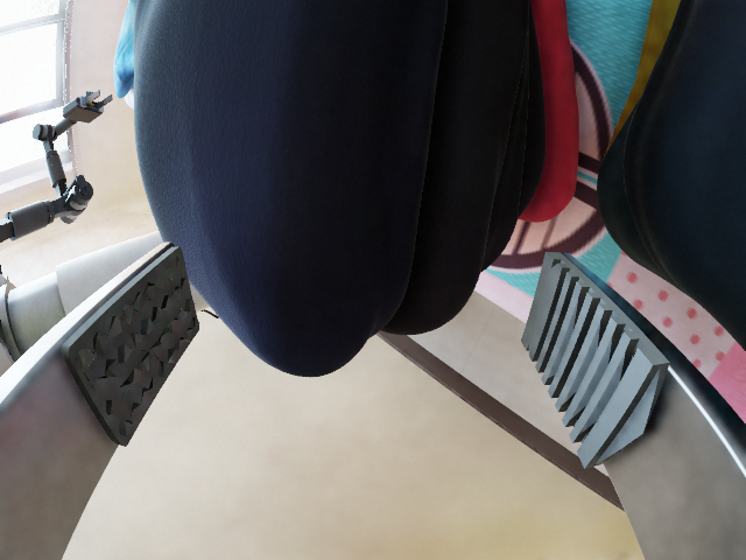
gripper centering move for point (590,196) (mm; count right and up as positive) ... (137, 0)
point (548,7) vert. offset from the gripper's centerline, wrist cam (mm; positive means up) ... 109
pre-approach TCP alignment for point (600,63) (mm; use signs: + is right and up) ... (137, 86)
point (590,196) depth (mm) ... 179
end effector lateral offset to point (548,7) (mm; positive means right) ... 95
